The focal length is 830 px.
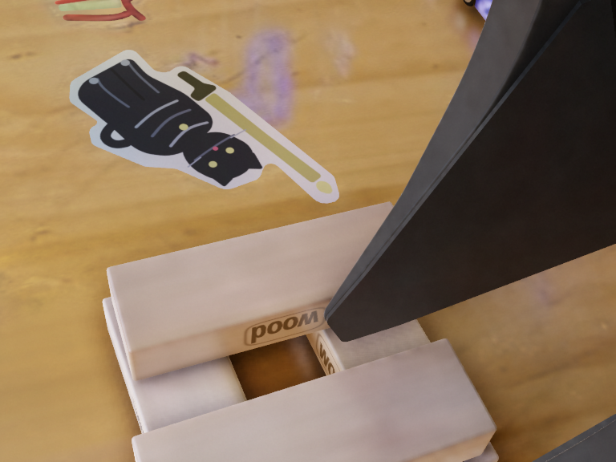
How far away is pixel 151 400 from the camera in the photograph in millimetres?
195

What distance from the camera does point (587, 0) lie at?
126 millimetres

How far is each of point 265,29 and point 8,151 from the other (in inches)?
4.05

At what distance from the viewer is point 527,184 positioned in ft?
0.520

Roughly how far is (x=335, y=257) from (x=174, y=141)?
0.085 meters

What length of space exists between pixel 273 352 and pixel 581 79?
0.379ft

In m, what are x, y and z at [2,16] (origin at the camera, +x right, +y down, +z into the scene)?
(-0.109, -0.077, 0.297)

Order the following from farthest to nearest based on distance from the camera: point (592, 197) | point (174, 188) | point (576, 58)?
point (174, 188) → point (592, 197) → point (576, 58)

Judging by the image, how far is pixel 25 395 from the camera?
0.209m

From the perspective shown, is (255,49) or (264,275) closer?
(264,275)

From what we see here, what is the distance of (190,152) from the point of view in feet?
0.868

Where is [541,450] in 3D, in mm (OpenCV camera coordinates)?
(59, 56, 212)

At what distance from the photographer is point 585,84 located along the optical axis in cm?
14.0

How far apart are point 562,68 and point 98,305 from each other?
0.466 ft

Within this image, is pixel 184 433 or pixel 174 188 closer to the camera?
pixel 184 433

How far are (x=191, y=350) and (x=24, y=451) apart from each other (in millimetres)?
48

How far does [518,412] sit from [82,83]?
0.174 meters

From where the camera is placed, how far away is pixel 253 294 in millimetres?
198

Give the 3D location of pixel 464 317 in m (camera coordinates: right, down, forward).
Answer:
(0.044, 0.024, 0.235)

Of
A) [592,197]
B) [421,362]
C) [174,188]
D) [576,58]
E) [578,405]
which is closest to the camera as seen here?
[576,58]

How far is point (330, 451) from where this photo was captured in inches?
6.90

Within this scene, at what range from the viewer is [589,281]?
24.7 centimetres

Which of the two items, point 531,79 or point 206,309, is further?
point 206,309
